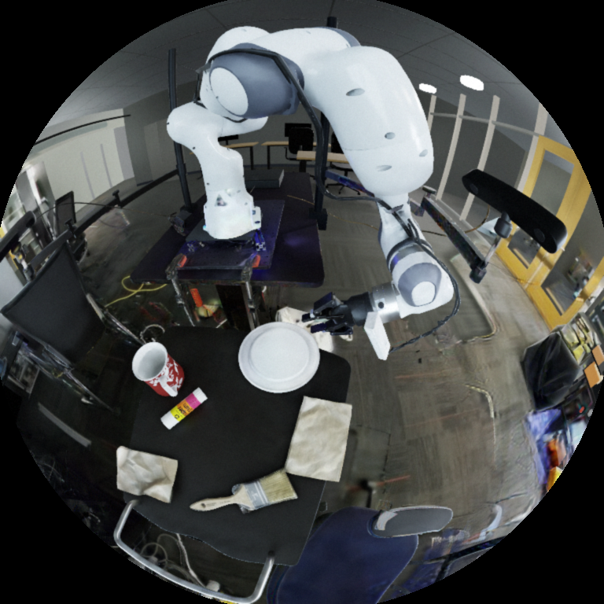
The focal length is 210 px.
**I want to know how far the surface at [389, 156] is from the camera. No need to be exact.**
~17 cm

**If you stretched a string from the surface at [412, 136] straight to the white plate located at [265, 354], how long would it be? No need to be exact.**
~48 cm

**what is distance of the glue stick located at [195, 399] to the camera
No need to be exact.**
~38 cm

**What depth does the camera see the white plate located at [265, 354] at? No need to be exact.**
~48 cm

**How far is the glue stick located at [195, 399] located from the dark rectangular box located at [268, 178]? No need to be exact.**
~106 cm

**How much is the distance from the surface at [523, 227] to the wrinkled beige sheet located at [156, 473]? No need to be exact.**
~71 cm

